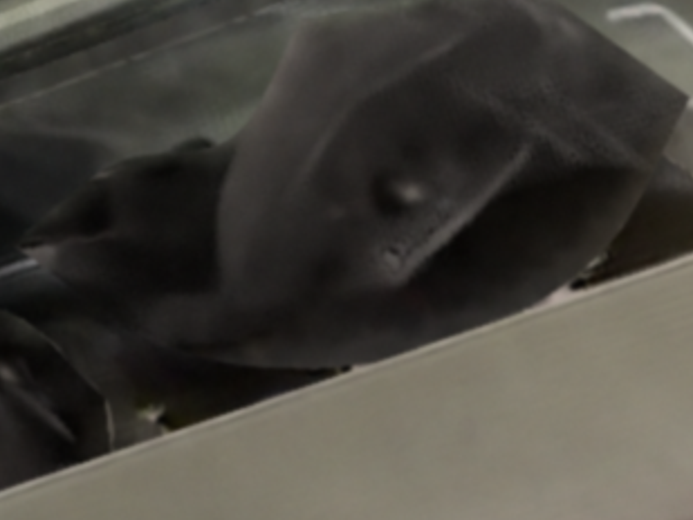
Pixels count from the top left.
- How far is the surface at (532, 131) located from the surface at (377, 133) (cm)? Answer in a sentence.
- That's roughly 3.5 cm.
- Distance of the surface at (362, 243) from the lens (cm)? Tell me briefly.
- Somewhere near 37.1 cm.
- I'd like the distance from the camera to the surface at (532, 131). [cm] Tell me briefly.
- 38.4 cm, roughly.
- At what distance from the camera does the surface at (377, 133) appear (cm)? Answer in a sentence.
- I'd say 36.9 cm.
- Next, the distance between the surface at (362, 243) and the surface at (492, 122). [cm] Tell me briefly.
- Roughly 3.7 cm.
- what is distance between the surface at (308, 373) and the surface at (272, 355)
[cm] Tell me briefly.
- Close to 15.2 cm.
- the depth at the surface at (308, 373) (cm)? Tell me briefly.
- Maybe 57.6 cm.
